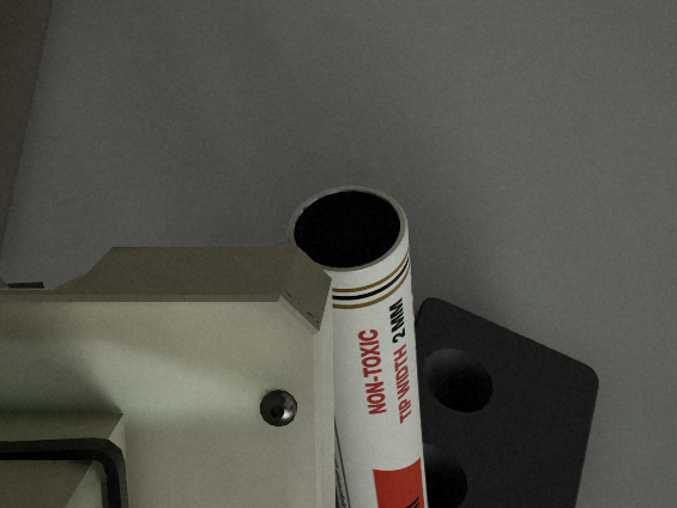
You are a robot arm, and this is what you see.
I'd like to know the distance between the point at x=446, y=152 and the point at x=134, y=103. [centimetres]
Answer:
Looks like 9.2cm.
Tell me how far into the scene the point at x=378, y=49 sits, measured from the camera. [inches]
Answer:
Looks like 15.3in.
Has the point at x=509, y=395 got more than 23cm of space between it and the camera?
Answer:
Yes.
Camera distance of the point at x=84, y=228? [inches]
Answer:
Roughly 12.7in from the viewpoint.
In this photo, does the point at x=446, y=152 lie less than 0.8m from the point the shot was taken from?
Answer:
Yes.
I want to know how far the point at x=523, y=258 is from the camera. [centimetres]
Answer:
Depth: 36.3cm.
